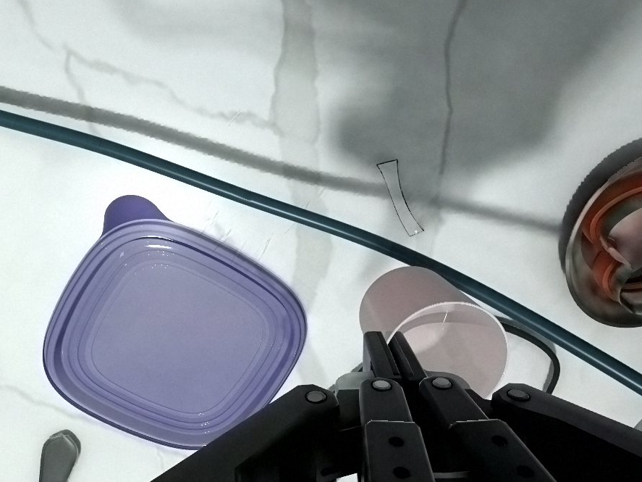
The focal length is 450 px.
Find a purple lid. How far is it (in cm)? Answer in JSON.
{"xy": [159, 353], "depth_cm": 33.5}
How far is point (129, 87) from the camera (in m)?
0.271
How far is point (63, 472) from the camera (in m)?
0.358
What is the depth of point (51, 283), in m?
0.309
